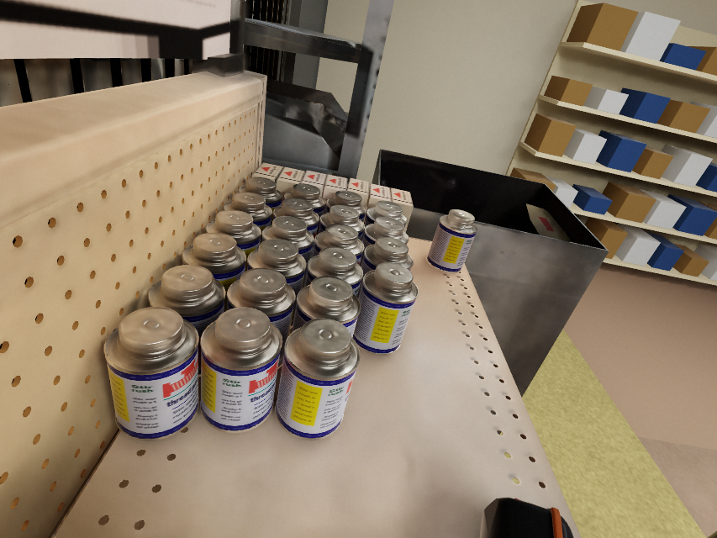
Query: the camera and the can at (443,245) less than 38 cm apart? True or false?
Result: false
Query: Where along the depth axis is the spot at pixel (429,400), counting from the camera? In centimeters, please.
Result: 42.3 cm
Query: Say the depth of the spot at pixel (321,350). In centimeters, please.
Result: 31.3 cm
Query: closest to cam between the spot at pixel (521,427) and the spot at pixel (170,126)?
Result: the spot at pixel (170,126)
Query: Depth of the spot at pixel (349,322) from the viewer? In centimeters, please.
Result: 38.5 cm
Query: Depth estimate for the spot at pixel (250,462), please. In centimeters, please.
Result: 32.3 cm
